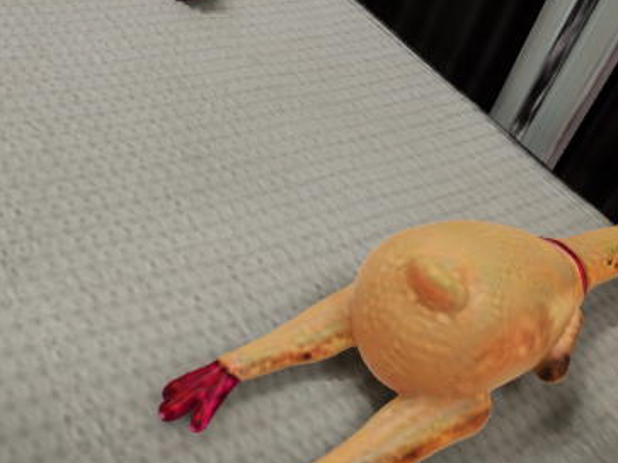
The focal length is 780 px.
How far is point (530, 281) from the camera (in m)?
0.30
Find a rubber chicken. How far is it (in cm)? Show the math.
Position in the image: (438, 353)
Endpoints: (380, 243), (488, 417)
Apparent size = √((488 - 380)² + (417 - 243)²) = 205 px
Real size ≈ 7.6 cm
Distance from the camera = focal length · real size / apparent size = 780 · 7.6 / 205 = 28.9 cm
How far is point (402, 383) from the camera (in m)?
0.29
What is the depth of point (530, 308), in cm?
29.0
